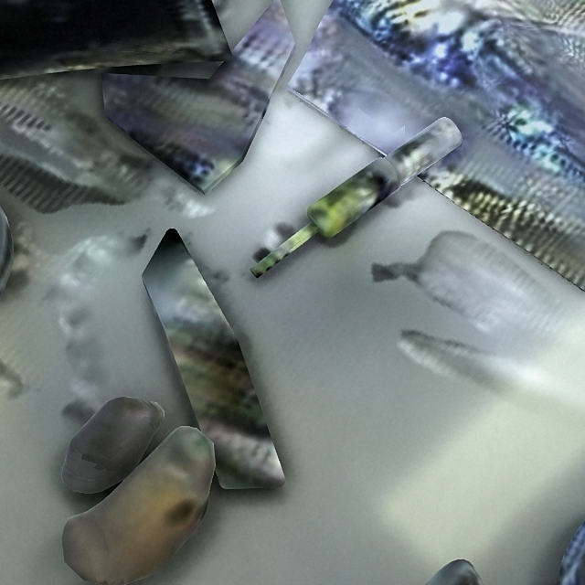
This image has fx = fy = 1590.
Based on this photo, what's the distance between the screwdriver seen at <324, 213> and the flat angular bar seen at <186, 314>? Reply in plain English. The real-world distance between the screwdriver seen at <324, 213> and the flat angular bar seen at <186, 314> is approximately 78 millimeters.
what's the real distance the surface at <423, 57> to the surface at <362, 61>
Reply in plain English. The distance of the surface at <423, 57> from the surface at <362, 61> is about 30 millimeters.
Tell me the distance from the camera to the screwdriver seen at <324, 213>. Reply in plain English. The distance from the camera to the screwdriver seen at <324, 213> is 723 millimeters.
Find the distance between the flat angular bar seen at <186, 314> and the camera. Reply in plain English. Along the camera's viewing axis, the flat angular bar seen at <186, 314> is 718 millimeters out.
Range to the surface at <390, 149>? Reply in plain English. The surface at <390, 149> appears at a camera distance of 747 millimeters.
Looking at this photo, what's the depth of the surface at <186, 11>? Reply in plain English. The camera is separated from the surface at <186, 11> by 750 millimeters.
